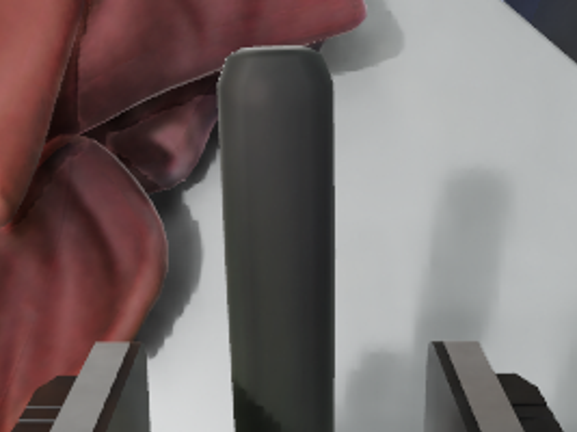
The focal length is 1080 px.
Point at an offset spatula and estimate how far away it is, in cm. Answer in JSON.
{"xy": [266, 305], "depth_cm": 16.4}
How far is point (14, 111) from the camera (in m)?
0.238
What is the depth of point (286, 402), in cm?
17.0
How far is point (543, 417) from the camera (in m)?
0.138
